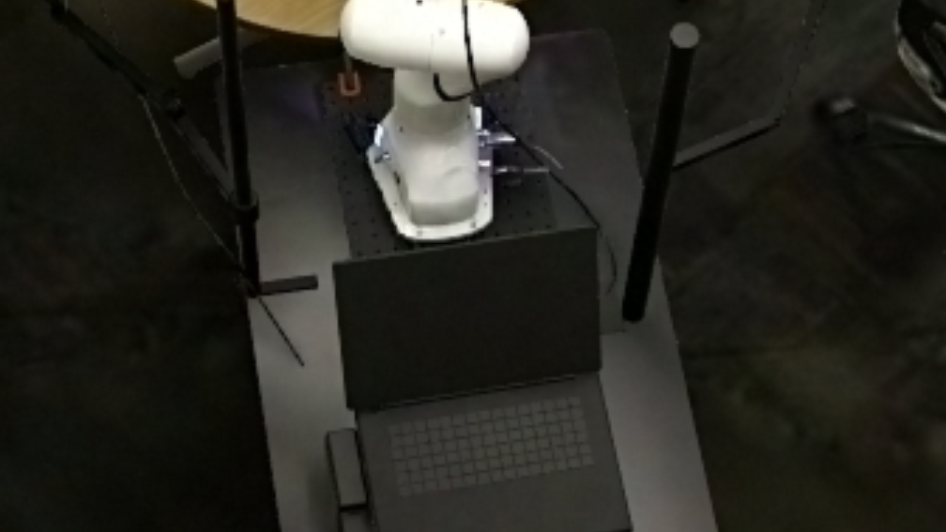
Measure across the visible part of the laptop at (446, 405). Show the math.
Actual size ≈ 34.4 cm
Endpoints: (355, 419), (602, 383)
Size in pixels = √((602 − 355)² + (419 − 383)²) = 250 px
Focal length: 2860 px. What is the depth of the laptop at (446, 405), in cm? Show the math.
Distance from the camera = focal length × actual size ÷ size in pixels = 2860 × 34.4 ÷ 250 = 393.5 cm
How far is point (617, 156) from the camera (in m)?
4.287
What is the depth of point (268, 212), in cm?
417.8
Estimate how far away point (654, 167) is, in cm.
373.8
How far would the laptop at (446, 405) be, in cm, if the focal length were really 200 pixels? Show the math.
Distance from the camera = focal length × actual size ÷ size in pixels = 200 × 34.4 ÷ 250 = 27.5 cm
